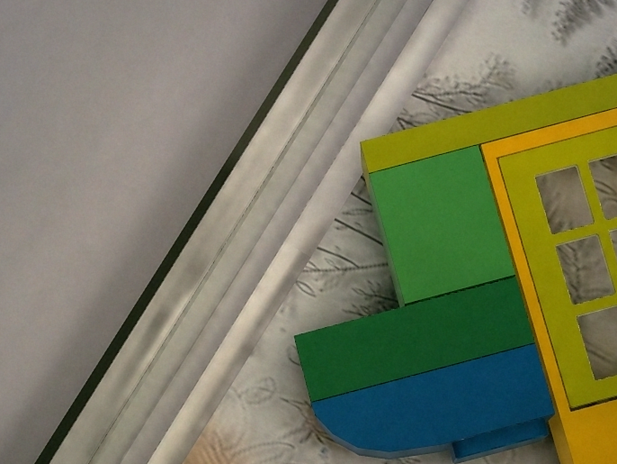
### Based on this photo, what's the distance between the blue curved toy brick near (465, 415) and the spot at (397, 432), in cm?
1.9cm

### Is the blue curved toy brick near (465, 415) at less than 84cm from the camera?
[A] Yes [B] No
A

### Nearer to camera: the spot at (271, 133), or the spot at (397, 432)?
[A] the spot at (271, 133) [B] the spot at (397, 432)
B

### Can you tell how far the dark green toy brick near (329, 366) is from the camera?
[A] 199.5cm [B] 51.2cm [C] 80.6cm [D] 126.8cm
B

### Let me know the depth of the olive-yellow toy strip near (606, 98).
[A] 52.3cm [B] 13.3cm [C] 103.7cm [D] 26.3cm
A

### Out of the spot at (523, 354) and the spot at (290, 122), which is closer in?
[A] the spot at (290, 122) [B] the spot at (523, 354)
B

